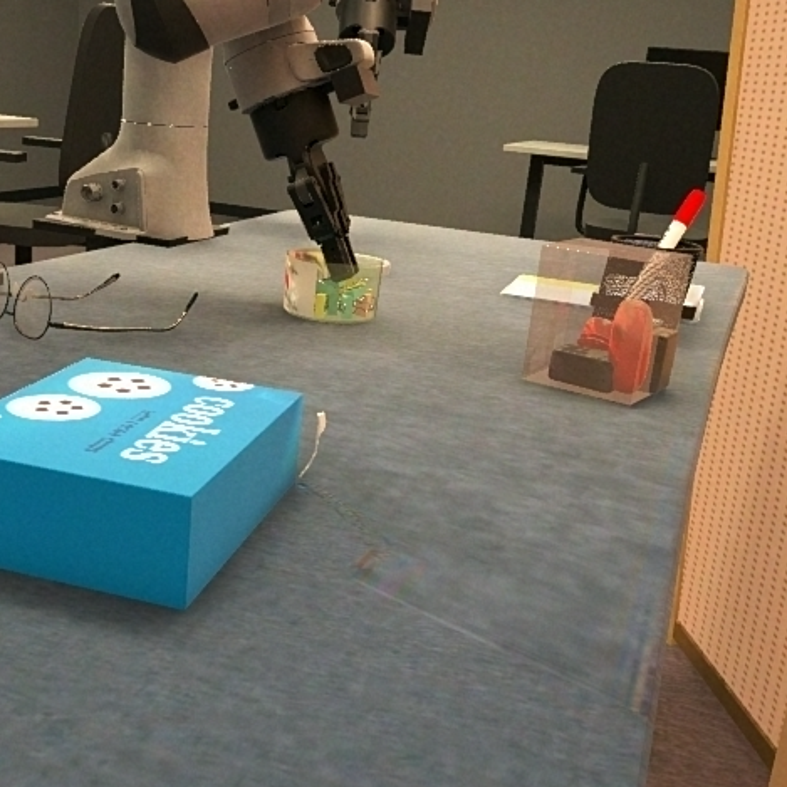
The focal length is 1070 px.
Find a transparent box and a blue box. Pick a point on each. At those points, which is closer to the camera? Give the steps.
Transparent box: at (611, 353), depth ≈ 80.7 cm
Blue box: at (54, 490), depth ≈ 44.9 cm
Depths: 44.9 < 80.7
Closer to the camera: blue box
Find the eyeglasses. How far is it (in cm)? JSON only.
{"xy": [26, 314], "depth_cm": 85.6}
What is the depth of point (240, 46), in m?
0.949
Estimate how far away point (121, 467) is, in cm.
45.4
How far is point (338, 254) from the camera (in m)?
0.989
